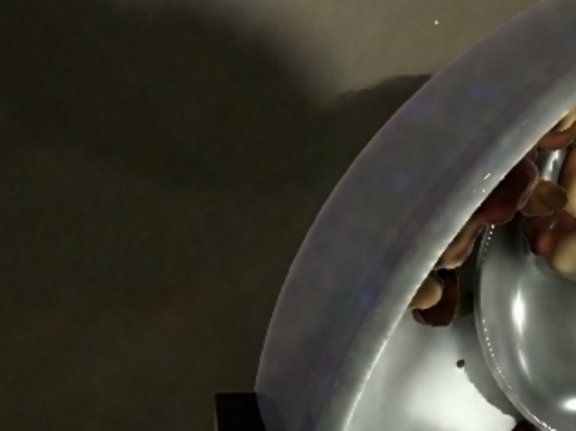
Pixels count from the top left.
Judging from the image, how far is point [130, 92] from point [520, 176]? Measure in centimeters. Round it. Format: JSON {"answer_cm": 11}
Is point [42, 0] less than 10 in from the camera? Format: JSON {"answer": true}
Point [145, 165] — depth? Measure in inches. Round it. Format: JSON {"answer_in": 7}
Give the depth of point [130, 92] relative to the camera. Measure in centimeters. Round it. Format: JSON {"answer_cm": 18}
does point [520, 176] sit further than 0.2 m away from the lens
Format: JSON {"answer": false}
